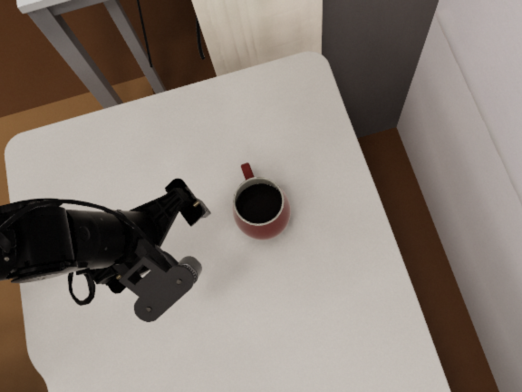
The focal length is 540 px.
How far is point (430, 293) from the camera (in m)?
1.536
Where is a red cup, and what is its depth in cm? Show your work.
Location: (252, 217)
Endpoints: (254, 238), (268, 178)
Size in pixels = √((268 − 254)² + (238 − 178)²) = 62 px
True size ≈ 9.7 cm
Distance from the camera = focal length × true size ÷ size in pixels = 540 × 9.7 ÷ 62 = 84.5 cm
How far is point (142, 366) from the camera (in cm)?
82.2
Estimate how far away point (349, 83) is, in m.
1.354
